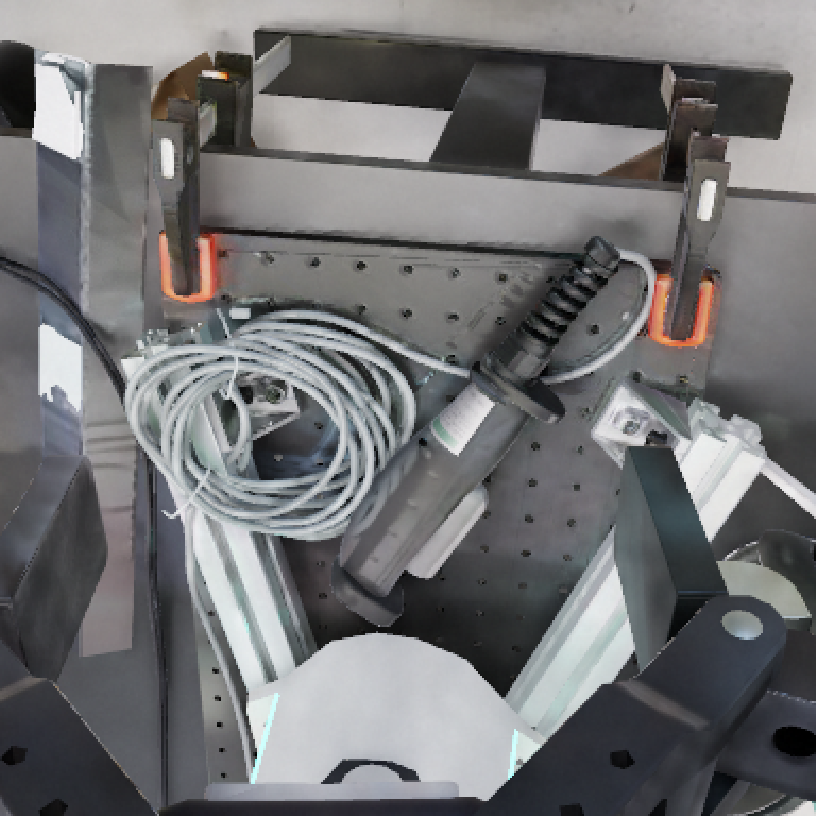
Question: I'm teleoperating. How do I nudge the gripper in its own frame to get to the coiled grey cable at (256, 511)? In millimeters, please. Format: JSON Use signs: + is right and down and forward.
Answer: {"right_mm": -84, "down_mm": 257, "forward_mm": 325}

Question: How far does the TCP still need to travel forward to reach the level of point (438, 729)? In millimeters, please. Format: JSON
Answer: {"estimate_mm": 258}

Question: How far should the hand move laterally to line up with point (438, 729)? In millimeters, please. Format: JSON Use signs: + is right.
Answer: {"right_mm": 18}

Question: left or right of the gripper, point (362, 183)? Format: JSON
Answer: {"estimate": "left"}

